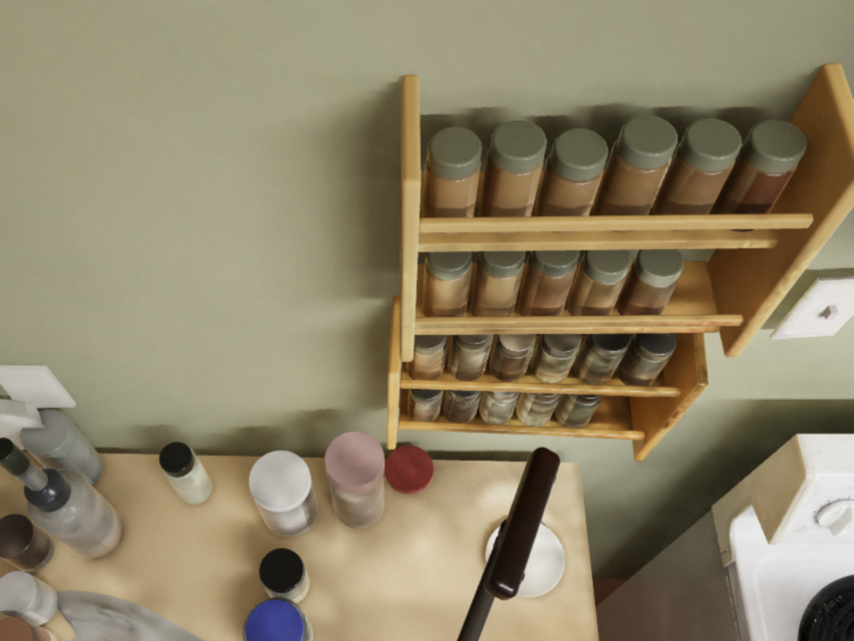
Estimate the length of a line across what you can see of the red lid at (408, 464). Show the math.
True size ≈ 7.5 cm
Opposite edges: (408, 445), (408, 494)
Size in the image = 494 − 445 = 49 px
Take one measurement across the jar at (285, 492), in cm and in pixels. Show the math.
True size ≈ 8.2 cm
Opposite edges: (257, 506), (311, 480)
Size in the image = √((311 − 257)² + (506 − 480)²) = 60 px
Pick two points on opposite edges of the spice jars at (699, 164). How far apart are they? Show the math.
True size ≈ 17.6 cm
Opposite edges: (545, 166), (798, 163)
Size in the image = √((798 − 545)² + (166 − 163)²) = 253 px
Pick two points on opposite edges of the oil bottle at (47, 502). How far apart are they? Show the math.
True size ≈ 8.2 cm
Opposite edges: (30, 519), (77, 473)
Size in the image = √((77 − 30)² + (519 − 473)²) = 66 px
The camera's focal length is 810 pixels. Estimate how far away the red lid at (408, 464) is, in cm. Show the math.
Distance = focal length × true size ÷ size in the image = 810 × 7.5 ÷ 49 = 124.0 cm
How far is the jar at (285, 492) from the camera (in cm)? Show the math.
Distance = focal length × true size ÷ size in the image = 810 × 8.2 ÷ 60 = 110.7 cm
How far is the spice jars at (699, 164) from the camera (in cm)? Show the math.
Distance = focal length × true size ÷ size in the image = 810 × 17.6 ÷ 253 = 56.3 cm
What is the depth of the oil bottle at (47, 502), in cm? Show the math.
Distance = focal length × true size ÷ size in the image = 810 × 8.2 ÷ 66 = 100.6 cm
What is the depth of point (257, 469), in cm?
110.2
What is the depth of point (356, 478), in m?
1.029
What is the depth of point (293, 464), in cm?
110.3
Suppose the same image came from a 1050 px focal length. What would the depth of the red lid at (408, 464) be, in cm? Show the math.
Distance = focal length × true size ÷ size in the image = 1050 × 7.5 ÷ 49 = 160.7 cm
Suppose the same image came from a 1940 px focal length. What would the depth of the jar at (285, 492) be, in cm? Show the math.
Distance = focal length × true size ÷ size in the image = 1940 × 8.2 ÷ 60 = 265.1 cm
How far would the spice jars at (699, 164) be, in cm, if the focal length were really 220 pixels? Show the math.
Distance = focal length × true size ÷ size in the image = 220 × 17.6 ÷ 253 = 15.3 cm
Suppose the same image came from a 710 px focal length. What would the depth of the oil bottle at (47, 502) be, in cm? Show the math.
Distance = focal length × true size ÷ size in the image = 710 × 8.2 ÷ 66 = 88.2 cm
